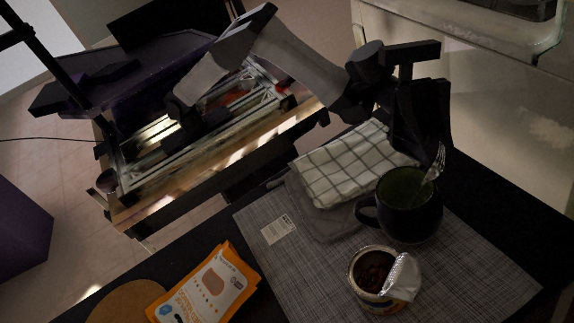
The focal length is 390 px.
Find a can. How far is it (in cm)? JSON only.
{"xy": [379, 304], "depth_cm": 55.5}
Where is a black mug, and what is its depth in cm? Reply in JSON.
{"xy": [403, 183], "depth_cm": 66.1}
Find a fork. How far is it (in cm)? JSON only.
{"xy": [432, 171], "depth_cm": 58.9}
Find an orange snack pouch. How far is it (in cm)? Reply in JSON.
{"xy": [208, 280], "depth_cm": 67.5}
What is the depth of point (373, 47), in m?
0.643
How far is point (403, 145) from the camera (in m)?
0.618
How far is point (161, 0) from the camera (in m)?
1.208
